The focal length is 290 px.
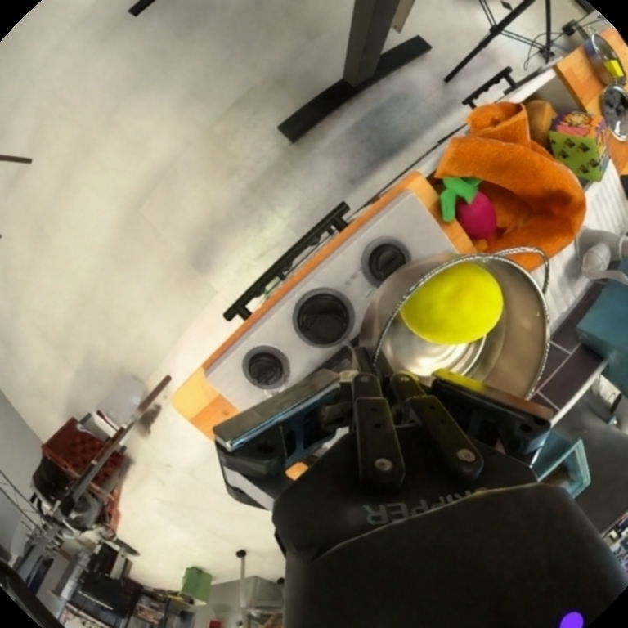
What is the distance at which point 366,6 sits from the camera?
308 millimetres

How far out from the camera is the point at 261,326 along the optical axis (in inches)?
10.93

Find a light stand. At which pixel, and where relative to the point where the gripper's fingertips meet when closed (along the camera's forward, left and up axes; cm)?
(455,71), offset (43.3, -41.9, 80.3)

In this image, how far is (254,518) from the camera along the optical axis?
119.1 cm

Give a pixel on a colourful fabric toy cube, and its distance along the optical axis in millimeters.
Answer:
(585, 140), 197 millimeters

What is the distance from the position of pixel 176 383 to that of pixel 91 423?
2.141 ft

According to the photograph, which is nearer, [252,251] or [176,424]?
[252,251]

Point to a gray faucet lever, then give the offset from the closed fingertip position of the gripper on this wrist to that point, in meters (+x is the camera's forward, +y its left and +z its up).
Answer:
(598, 266), offset (0.040, -0.293, 0.082)

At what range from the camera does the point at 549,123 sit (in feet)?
0.797

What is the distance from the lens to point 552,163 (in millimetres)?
196

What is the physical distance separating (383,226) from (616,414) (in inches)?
21.58

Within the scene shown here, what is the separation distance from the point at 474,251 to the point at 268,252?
0.652 m

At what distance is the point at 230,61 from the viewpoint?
0.648 metres

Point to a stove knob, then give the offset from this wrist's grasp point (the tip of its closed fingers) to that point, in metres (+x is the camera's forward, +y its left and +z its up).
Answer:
(316,320), offset (0.082, 0.030, 0.022)

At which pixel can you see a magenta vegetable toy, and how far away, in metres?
(467, 213), 0.263 metres

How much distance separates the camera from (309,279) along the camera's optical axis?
0.267m

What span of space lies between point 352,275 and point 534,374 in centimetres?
17.9

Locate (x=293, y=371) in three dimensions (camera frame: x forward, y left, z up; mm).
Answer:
(291, 22, -60)

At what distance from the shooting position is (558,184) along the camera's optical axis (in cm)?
19.8

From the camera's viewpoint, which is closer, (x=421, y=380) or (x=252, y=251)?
(x=421, y=380)

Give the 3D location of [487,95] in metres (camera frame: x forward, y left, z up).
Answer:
(0.662, -0.608, 0.765)

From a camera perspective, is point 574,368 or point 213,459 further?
point 213,459
